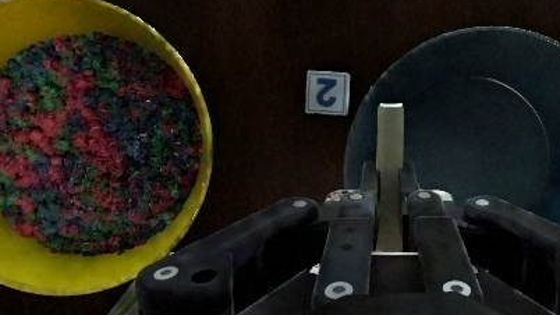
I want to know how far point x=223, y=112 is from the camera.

0.360 metres

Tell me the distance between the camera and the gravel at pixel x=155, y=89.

0.331 metres

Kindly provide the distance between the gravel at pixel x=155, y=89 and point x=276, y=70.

0.080 metres

